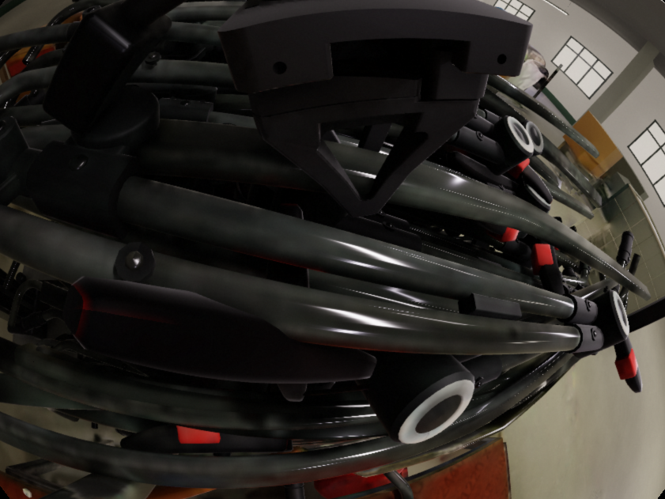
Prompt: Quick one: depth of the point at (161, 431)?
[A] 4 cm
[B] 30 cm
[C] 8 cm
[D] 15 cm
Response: D

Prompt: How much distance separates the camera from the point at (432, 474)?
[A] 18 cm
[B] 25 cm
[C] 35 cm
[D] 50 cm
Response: C

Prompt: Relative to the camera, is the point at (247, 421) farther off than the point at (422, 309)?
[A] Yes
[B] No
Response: A

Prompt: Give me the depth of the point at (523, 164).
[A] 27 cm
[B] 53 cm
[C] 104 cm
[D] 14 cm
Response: A

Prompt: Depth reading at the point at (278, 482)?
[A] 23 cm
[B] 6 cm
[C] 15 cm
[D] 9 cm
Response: C

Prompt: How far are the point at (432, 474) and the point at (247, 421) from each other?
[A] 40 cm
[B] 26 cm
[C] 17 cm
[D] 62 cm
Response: A

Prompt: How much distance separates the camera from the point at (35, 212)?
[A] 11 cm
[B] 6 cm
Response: A

